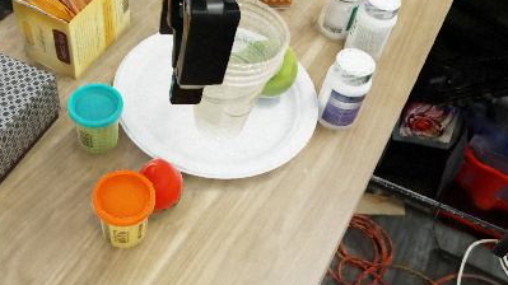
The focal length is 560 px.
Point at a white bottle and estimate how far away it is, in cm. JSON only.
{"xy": [363, 33], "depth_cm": 65.6}
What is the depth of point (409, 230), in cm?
179.1
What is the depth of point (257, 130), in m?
0.596
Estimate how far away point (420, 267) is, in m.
1.710
